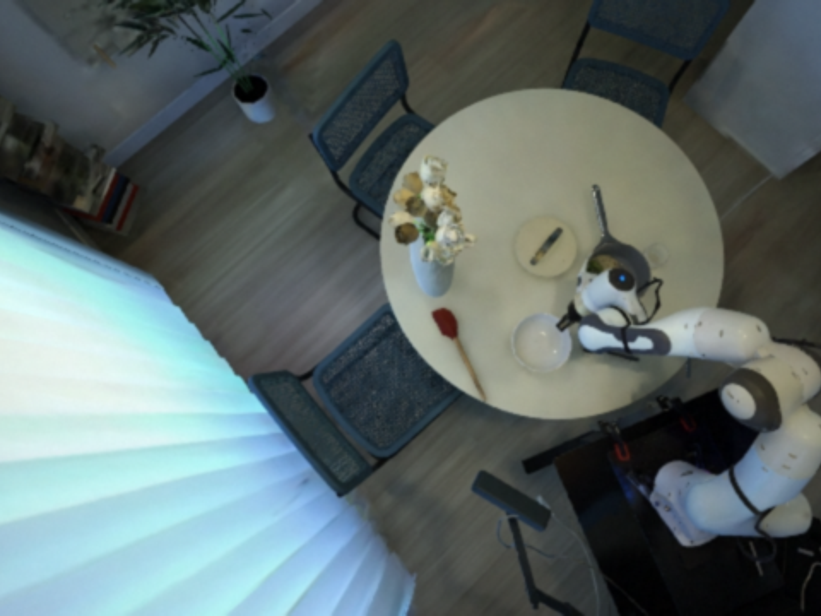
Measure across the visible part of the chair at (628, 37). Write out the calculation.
Physical size ≈ 45.5 cm
Opposite edges: (586, 20), (690, 63)
Apparent size = √((690 - 586)² + (63 - 20)²) = 113 px
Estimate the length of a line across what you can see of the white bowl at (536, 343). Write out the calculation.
Physical size ≈ 18.1 cm
Opposite edges: (511, 342), (571, 342)
Apparent size = 571 - 511 = 60 px
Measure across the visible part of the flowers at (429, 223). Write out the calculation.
Physical size ≈ 21.5 cm
Opposite edges: (410, 173), (446, 264)
Apparent size = √((446 - 410)² + (264 - 173)²) = 98 px
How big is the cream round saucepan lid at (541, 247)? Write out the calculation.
Physical size ≈ 20.0 cm
Opposite edges: (514, 247), (575, 247)
Apparent size = 575 - 514 = 61 px
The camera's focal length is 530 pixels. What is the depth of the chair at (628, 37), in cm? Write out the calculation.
Depth = focal length · physical size / apparent size = 530 · 45.5 / 113 = 213.4 cm
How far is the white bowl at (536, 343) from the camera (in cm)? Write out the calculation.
Depth = focal length · physical size / apparent size = 530 · 18.1 / 60 = 159.9 cm
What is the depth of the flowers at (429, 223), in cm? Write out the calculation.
Depth = focal length · physical size / apparent size = 530 · 21.5 / 98 = 116.3 cm
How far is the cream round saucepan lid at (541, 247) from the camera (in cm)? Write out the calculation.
Depth = focal length · physical size / apparent size = 530 · 20.0 / 61 = 173.8 cm
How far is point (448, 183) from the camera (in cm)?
178.1
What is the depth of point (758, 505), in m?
1.049
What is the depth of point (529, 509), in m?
1.074
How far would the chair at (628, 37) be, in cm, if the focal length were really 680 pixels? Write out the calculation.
Depth = focal length · physical size / apparent size = 680 · 45.5 / 113 = 273.8 cm
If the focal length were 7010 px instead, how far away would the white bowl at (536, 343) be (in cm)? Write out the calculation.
Depth = focal length · physical size / apparent size = 7010 · 18.1 / 60 = 2114.7 cm
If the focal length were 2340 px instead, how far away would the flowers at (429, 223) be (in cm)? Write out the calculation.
Depth = focal length · physical size / apparent size = 2340 · 21.5 / 98 = 513.4 cm
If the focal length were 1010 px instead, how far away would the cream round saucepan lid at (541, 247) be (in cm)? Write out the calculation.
Depth = focal length · physical size / apparent size = 1010 · 20.0 / 61 = 331.1 cm
